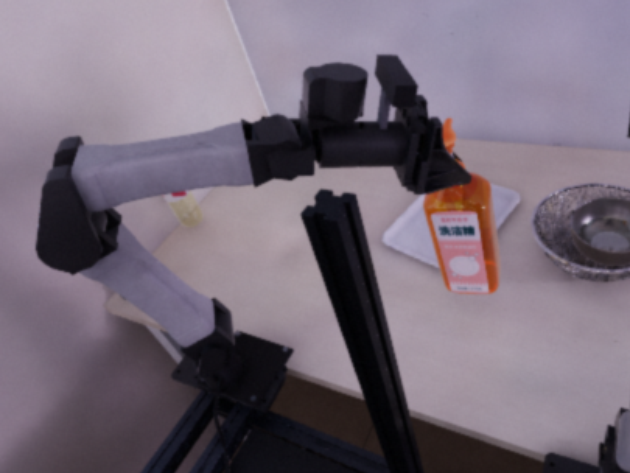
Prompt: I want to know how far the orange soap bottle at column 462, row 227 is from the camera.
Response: Roughly 665 millimetres.

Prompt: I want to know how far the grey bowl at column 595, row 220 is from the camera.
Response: Roughly 838 millimetres.

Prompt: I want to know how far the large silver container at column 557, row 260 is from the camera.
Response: Roughly 767 millimetres.

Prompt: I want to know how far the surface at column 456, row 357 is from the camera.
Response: Roughly 771 millimetres.

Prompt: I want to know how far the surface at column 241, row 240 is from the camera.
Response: Roughly 1126 millimetres.

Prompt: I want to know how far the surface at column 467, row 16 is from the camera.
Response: Roughly 960 millimetres.

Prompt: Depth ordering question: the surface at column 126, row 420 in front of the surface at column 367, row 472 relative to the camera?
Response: No.

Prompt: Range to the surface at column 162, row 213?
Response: Roughly 1191 millimetres.

